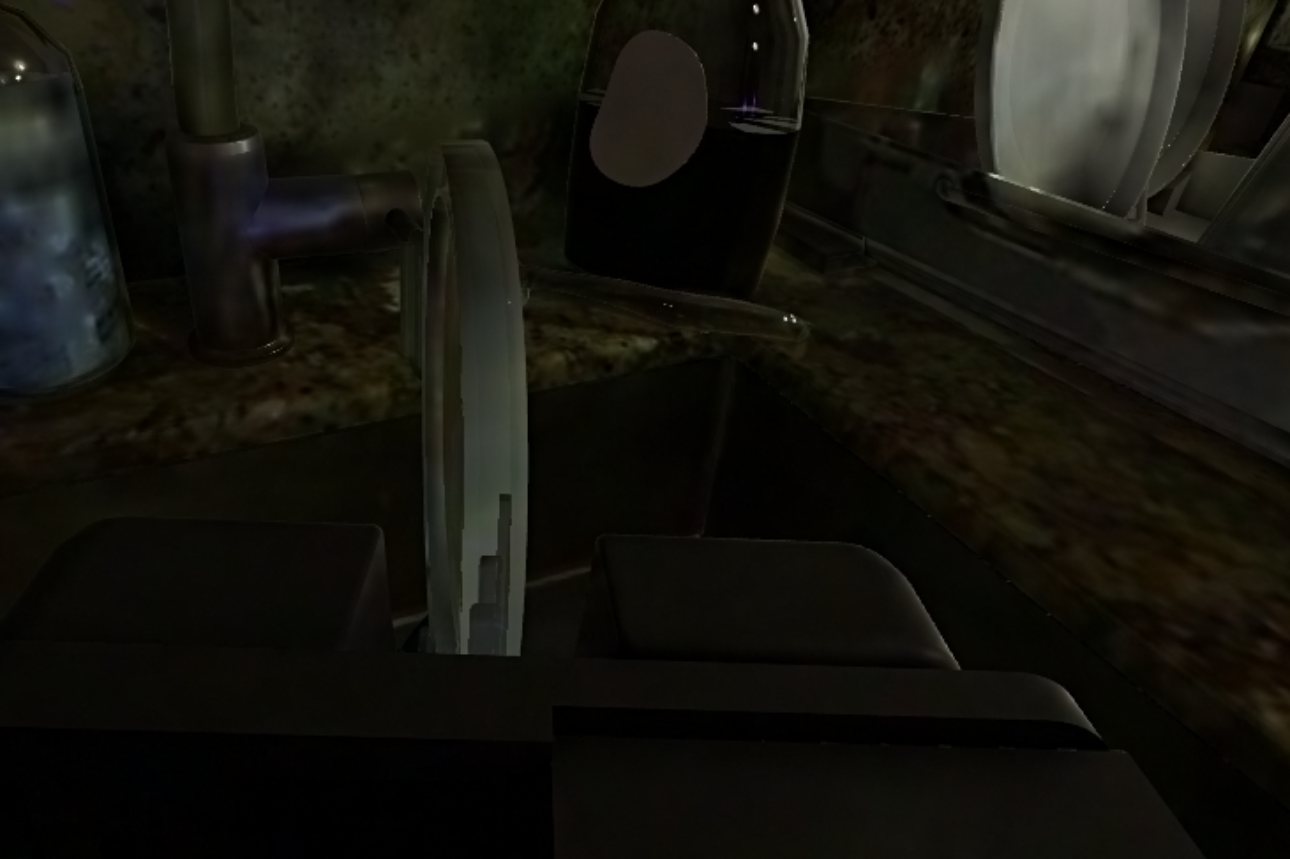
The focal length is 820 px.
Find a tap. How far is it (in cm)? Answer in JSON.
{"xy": [232, 268], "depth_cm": 37.5}
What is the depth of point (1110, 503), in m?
0.342
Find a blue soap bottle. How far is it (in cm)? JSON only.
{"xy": [2, 127], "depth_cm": 30.9}
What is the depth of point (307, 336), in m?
0.425
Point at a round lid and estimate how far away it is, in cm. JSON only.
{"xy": [477, 381], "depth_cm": 15.3}
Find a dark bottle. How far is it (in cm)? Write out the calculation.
Pixel: (689, 217)
Edge pixels: (584, 64), (804, 95)
Span in pixels = sqrt((804 - 584)**2 + (95 - 64)**2) = 222 px
Physical span ~ 11.7 cm
Distance = focal length * physical span / span in pixels = 820 * 11.7 / 222 = 43.2 cm
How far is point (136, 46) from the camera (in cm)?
41.2
